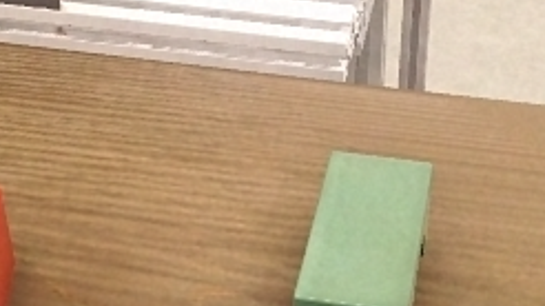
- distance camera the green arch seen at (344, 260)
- The depth is 35.7 centimeters.
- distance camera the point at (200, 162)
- The depth is 43.3 centimeters.
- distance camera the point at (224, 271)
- The depth is 39.6 centimeters.
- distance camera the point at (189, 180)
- The depth is 42.6 centimeters.
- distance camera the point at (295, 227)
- The depth is 41.0 centimeters.
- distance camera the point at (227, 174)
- The depth is 42.9 centimeters.
